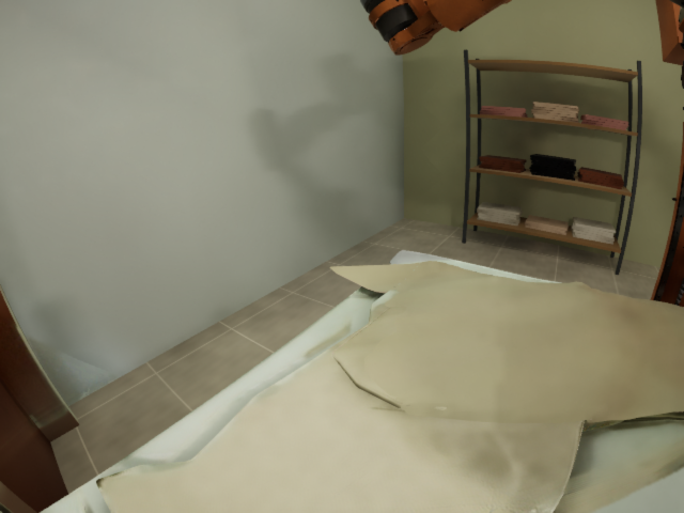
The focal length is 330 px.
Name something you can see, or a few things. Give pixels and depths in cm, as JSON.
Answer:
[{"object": "plain beige fabric panel", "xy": [572, 350], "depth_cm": 17.0}]

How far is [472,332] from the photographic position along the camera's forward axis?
20.3 cm

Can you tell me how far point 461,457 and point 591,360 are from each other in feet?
0.35

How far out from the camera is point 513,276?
12.03 inches

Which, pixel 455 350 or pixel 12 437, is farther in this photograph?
pixel 12 437

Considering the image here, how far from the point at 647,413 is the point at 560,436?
0.07m

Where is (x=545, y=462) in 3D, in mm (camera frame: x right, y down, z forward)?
(95, 96, 114)

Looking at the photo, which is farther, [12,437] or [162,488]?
[12,437]

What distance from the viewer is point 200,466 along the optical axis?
0.417 ft

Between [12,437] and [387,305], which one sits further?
[12,437]

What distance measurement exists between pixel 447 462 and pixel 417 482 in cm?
1.8

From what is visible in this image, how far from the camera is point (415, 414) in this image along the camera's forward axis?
0.15 meters

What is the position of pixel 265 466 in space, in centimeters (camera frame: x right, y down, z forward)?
(-3.5, 9.7, 13.0)

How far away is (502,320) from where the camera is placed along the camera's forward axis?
0.21 metres

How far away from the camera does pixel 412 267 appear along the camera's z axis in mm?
319

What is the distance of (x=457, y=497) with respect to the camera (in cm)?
10.8

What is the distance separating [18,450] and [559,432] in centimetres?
114.7

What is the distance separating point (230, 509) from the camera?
10.7 centimetres
